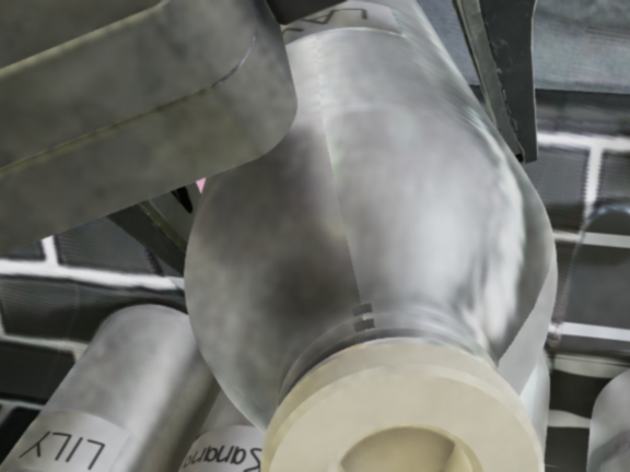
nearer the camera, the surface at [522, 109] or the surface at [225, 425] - the surface at [522, 109]
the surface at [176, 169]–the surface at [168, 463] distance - 11.4in
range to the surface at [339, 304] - 5.3in
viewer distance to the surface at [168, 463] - 14.6in
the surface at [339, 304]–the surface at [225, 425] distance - 9.1in
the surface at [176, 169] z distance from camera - 3.9in
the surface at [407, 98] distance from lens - 6.4in
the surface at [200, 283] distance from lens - 6.2in
